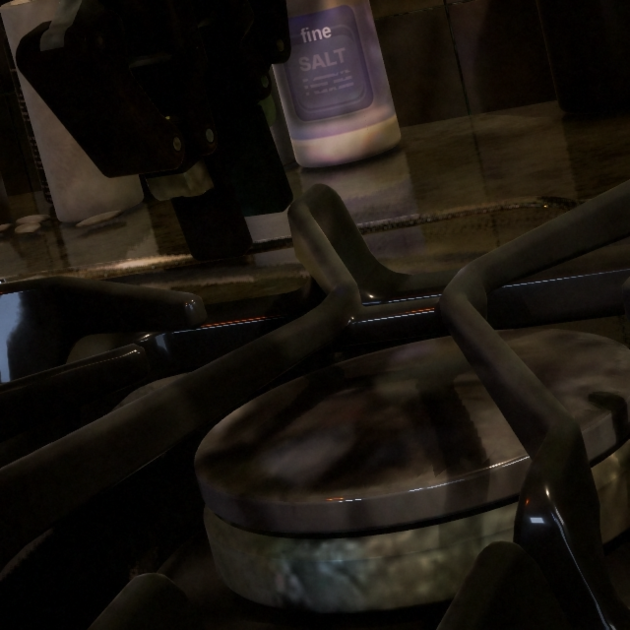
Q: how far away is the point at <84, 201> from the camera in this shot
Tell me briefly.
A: 85.0cm from the camera.
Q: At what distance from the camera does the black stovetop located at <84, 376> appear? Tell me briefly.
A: 40.0cm.
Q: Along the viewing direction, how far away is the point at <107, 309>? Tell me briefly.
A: Close to 45.8cm.
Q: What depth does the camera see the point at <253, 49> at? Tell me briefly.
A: About 70.5cm.
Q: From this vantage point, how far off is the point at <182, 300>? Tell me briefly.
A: Depth: 43.2cm.
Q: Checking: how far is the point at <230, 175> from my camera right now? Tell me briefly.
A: Around 72.6cm.
